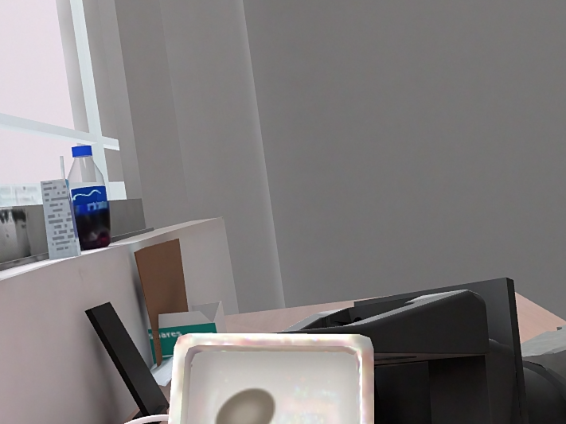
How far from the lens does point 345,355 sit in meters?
0.142

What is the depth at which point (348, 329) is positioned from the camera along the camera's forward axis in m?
0.181

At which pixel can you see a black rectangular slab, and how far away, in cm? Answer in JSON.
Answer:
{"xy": [130, 375], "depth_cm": 82.2}

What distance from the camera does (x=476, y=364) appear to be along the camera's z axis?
0.679ft

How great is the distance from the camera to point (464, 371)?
209 millimetres

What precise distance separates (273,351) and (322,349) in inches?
0.41

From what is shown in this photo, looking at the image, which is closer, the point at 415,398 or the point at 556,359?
the point at 415,398

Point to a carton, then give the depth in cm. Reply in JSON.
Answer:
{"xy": [58, 243], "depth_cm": 83.0}

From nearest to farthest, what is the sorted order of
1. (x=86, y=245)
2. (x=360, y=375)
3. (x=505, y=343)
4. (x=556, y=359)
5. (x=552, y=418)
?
1. (x=360, y=375)
2. (x=505, y=343)
3. (x=552, y=418)
4. (x=556, y=359)
5. (x=86, y=245)

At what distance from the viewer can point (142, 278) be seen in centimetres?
99.4

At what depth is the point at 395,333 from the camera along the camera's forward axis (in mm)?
188

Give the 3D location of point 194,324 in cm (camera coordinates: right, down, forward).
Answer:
(-14.0, 18.0, 104.8)

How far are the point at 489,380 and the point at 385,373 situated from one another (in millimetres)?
53

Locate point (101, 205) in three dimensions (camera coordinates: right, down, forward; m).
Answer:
(-0.276, -0.009, 1.005)

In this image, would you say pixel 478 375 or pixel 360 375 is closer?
pixel 360 375

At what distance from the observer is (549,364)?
0.308 m

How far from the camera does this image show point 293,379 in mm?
141

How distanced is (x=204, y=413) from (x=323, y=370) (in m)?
0.027

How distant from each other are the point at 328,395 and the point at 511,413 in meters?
0.102
